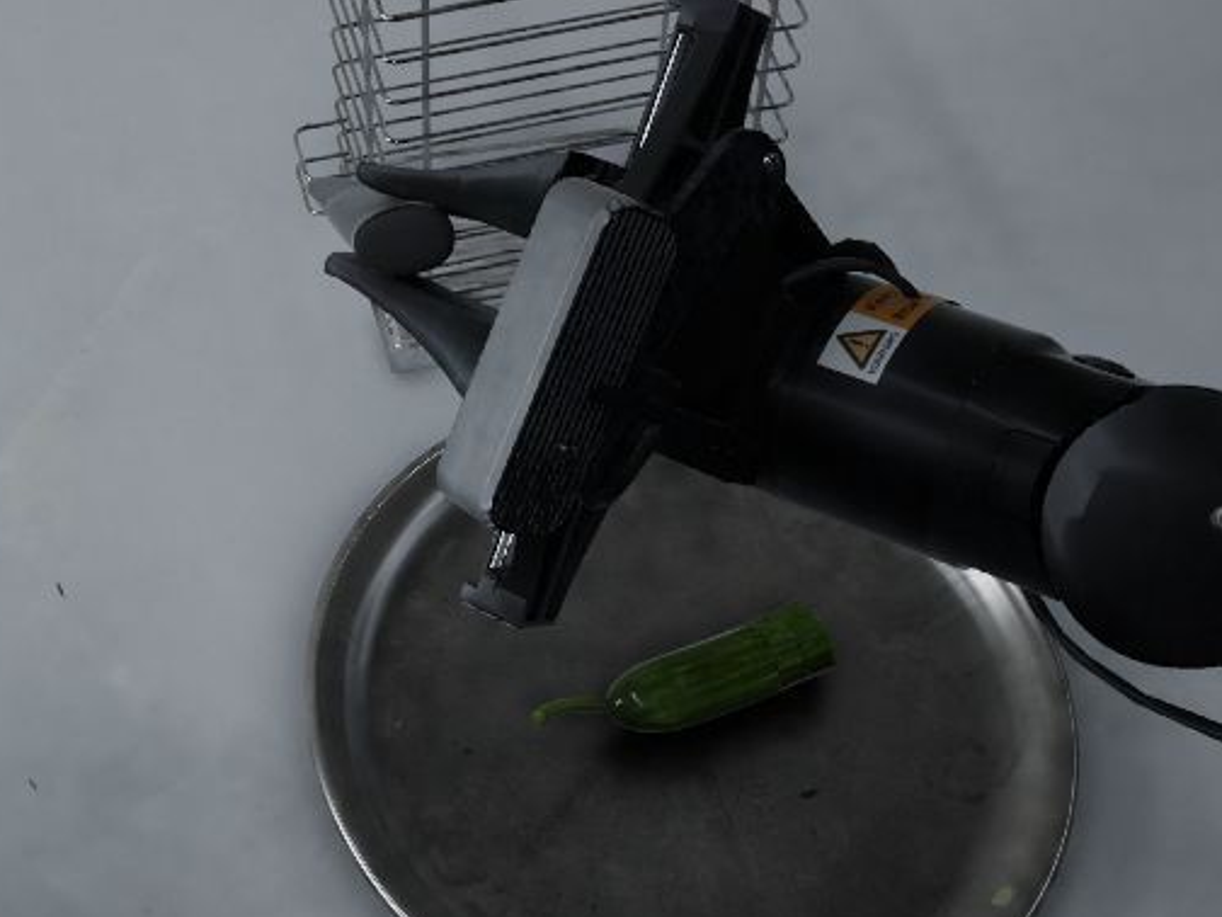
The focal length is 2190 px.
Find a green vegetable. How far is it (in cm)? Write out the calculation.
Pixel: (718, 685)
Edge pixels: (644, 662), (669, 730)
Span in pixels = √((669 - 644)² + (730 - 662)²) = 72 px
True span ≈ 2.4 cm
Distance from the camera = focal length · true span / span in pixels = 2190 · 2.4 / 72 = 73.0 cm
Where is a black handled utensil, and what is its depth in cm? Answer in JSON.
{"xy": [396, 229], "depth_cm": 56.0}
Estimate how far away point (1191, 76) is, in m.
0.964
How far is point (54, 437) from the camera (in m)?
0.814
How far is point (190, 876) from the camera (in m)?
0.709
